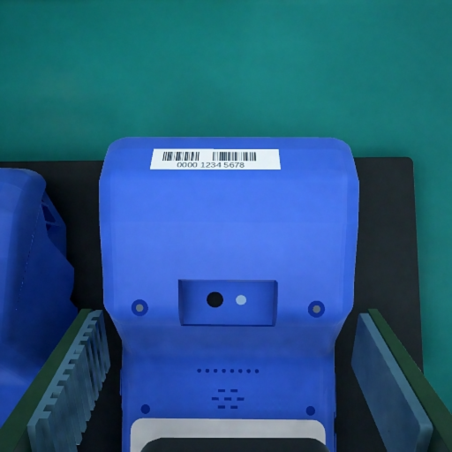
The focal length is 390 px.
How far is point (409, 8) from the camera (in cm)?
18.0
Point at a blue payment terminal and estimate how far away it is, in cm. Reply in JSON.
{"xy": [246, 340], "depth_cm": 12.5}
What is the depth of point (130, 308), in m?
0.110
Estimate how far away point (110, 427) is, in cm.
15.8
